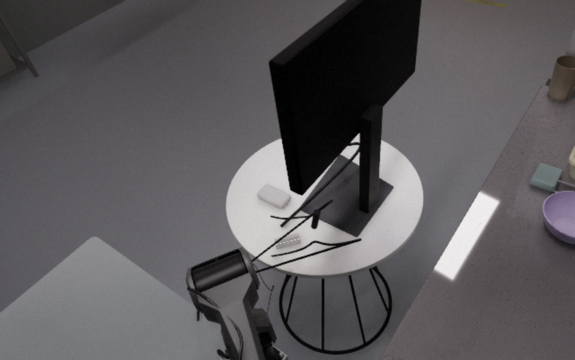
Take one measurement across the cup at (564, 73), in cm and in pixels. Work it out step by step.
Physical size ≈ 13.1 cm
Opposite edges: (557, 101), (570, 55)
Size in the image = √((570 - 557)² + (101 - 55)²) = 48 px
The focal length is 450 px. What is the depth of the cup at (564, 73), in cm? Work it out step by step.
Distance = focal length · physical size / size in the image = 450 · 13.1 / 48 = 122.8 cm
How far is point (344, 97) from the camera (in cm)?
95.5
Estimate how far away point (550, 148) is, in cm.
119.0
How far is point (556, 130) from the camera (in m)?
1.237
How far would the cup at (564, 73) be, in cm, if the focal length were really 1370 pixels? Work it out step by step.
Distance = focal length · physical size / size in the image = 1370 · 13.1 / 48 = 373.9 cm
